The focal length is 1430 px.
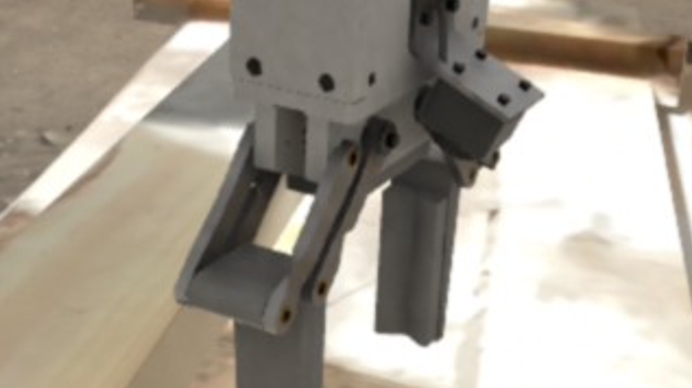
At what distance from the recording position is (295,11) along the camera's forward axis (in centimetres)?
38.6

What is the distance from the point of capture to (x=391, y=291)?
0.505m

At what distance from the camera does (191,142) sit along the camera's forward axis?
0.842m

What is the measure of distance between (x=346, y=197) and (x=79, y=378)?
212 mm

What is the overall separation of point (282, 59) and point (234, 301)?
0.067 metres

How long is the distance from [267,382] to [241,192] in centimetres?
5.8

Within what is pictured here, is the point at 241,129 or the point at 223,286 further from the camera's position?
the point at 241,129

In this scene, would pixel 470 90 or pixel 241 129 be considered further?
pixel 241 129

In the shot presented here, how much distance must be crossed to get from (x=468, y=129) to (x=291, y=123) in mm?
51

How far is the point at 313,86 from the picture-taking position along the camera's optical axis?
1.282ft

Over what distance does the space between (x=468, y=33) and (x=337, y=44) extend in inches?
3.00

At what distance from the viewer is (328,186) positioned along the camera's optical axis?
1.298 ft

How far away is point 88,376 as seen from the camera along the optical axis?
579 millimetres

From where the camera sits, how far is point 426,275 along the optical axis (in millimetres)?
493

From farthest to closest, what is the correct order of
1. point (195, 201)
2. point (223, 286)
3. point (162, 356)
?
point (195, 201) → point (162, 356) → point (223, 286)

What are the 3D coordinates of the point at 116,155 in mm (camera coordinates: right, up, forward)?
(-129, 22, 815)

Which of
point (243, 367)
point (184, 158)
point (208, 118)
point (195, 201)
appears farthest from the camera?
point (208, 118)

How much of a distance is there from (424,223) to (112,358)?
17.1 centimetres

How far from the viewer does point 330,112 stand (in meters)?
0.391

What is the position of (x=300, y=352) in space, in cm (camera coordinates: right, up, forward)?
(-1.3, -4.5, 41.3)

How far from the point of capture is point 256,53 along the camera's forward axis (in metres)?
0.396

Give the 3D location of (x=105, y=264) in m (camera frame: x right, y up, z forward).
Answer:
(-0.112, -0.033, 0.678)

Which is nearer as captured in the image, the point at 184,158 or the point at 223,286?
the point at 223,286
